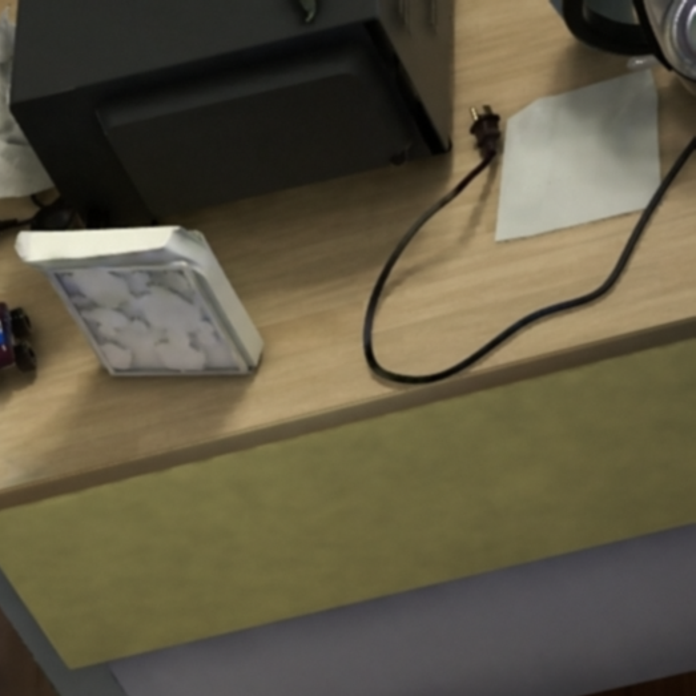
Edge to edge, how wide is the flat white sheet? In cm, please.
around 14 cm
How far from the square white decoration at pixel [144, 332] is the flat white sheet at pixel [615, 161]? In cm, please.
around 44 cm
